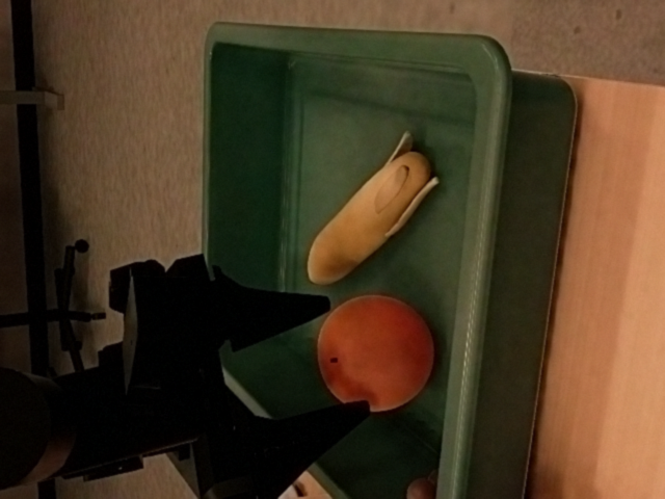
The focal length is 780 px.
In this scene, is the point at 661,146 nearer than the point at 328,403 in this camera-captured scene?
Yes

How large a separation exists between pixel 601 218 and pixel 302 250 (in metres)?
0.303

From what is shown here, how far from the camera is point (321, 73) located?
1.905 feet

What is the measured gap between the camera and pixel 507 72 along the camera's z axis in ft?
1.050

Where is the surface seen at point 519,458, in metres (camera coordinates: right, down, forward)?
(0.099, 0.111, 0.411)

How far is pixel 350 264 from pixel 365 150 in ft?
0.261

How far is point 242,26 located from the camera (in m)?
0.536

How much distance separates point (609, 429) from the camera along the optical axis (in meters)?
0.375

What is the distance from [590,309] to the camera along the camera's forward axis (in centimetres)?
37.9

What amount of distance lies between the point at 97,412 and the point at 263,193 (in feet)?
0.854

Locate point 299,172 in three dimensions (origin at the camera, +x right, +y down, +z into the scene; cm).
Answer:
(-2.6, -6.2, 62.5)

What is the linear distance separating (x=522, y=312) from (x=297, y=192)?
28.8 cm

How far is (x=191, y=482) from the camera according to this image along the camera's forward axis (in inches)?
37.83

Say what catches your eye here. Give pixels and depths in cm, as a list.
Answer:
- half peeled banana (380,191): 47.6 cm

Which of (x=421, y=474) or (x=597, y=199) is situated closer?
(x=597, y=199)

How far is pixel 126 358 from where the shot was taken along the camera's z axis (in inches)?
17.12

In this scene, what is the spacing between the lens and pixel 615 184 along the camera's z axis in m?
0.359
